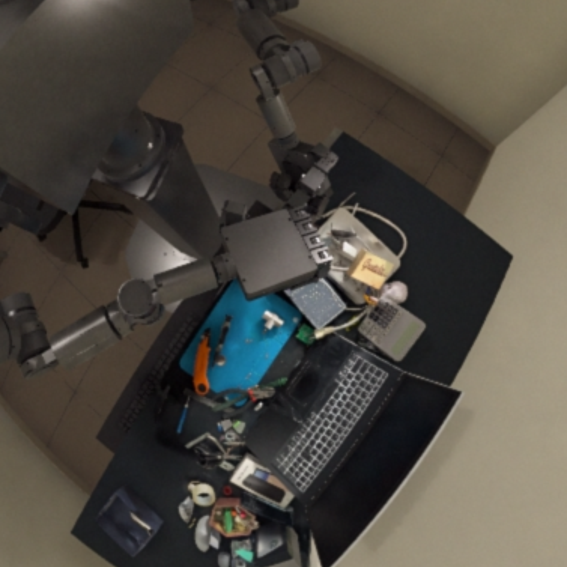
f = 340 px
A string stretched from the black product box at column 275, row 540 to the black laptop at column 354, row 412 would measure 0.40 m.
The camera's distance to the black product box at column 275, row 540 comes out to 0.68 m.
The z-distance from the camera to the black laptop at column 354, row 412 is 0.70 m.
Of the two, pixel column 98, row 278 and the blue silicone mat at column 235, row 342, the farther is pixel column 98, row 278.
From the viewpoint of this photo, the dark blue box at column 118, row 525 is 0.76 m away.
Measured from the camera, pixel column 259, row 83 is 0.52 m away.
